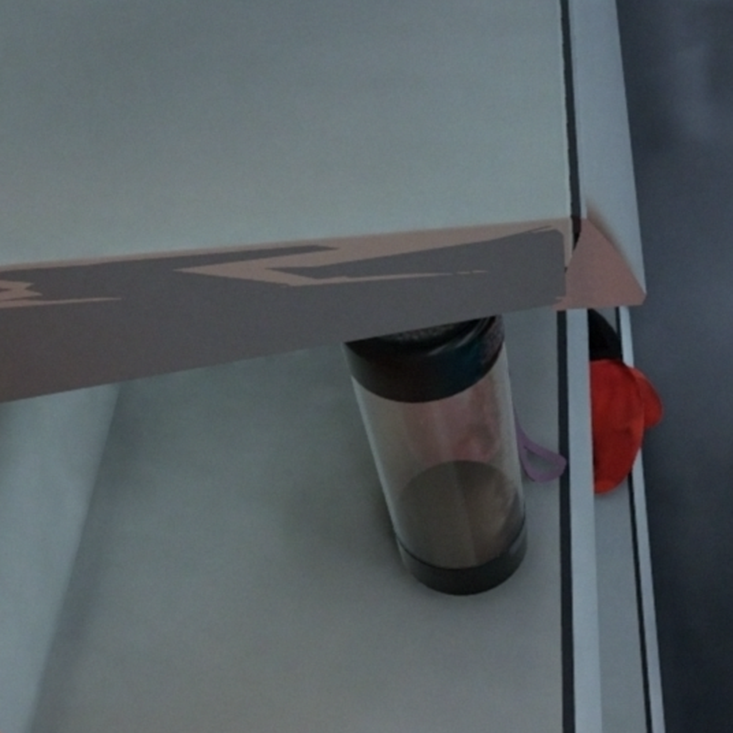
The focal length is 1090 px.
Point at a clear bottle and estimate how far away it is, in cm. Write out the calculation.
Position in the image: (436, 447)
Opposite edges: (384, 492), (517, 462)
Span in the image = √((517 - 384)² + (492 - 462)²) = 136 px
Physical span ≈ 6.9 cm
Depth = focal length × physical span / span in the image = 1090 × 6.9 / 136 = 55.3 cm
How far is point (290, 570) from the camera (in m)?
0.651
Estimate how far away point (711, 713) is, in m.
1.227
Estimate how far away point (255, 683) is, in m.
0.611
